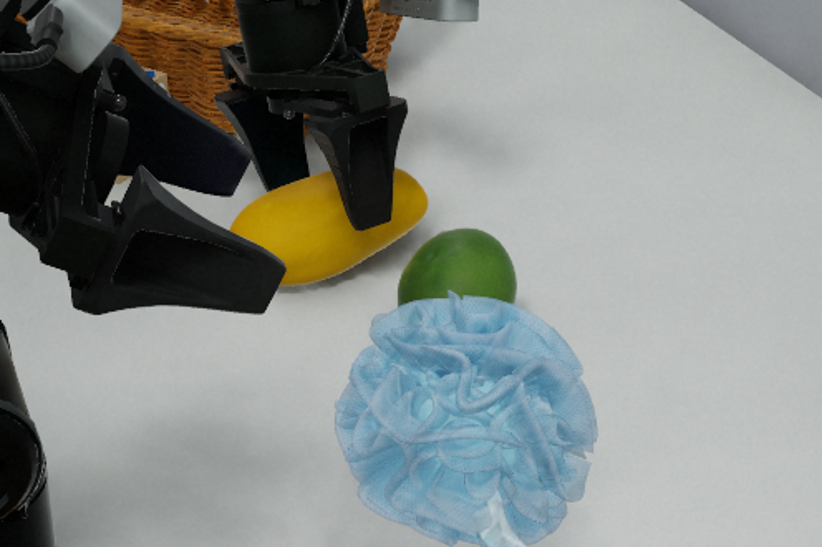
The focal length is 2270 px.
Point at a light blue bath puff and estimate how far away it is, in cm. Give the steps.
Location: (488, 392)
Edges: (351, 368), (588, 471)
Apparent span = √((588 − 351)² + (471 − 368)²) = 258 px
True span ≈ 12.4 cm
Depth = focal length × true span ÷ apparent span = 2270 × 12.4 ÷ 258 = 109.1 cm
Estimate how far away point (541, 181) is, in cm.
142.1
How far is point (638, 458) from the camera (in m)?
1.167
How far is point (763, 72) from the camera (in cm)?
154.9
